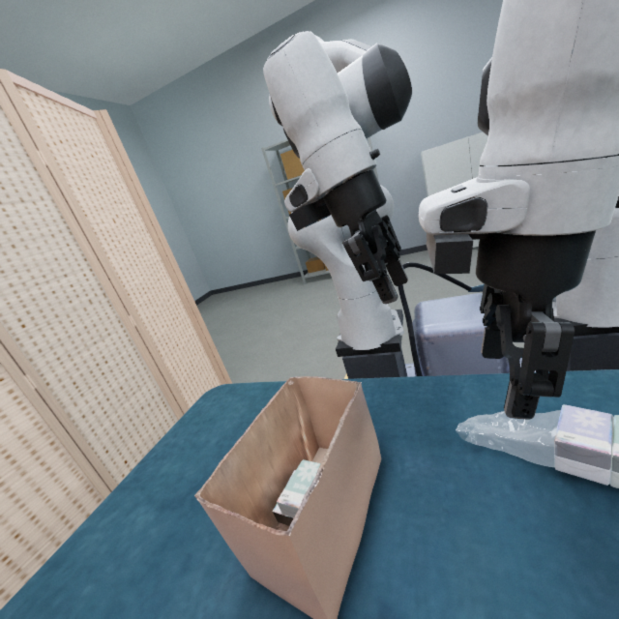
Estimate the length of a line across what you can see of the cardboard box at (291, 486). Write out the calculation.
Actual span ≈ 21.2 cm
Opposite edges: (218, 464), (367, 509)
Span in the image = √((367 - 218)² + (509 - 464)²) = 156 px
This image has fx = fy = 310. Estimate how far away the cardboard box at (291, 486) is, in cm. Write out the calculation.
Distance from the camera = focal length · actual span / span in the image = 310 · 21.2 / 156 = 42.1 cm
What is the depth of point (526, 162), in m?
0.200
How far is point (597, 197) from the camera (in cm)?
19.5
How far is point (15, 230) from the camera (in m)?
0.899
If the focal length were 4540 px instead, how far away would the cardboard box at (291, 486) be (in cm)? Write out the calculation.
Distance from the camera = focal length · actual span / span in the image = 4540 · 21.2 / 156 = 617.0 cm
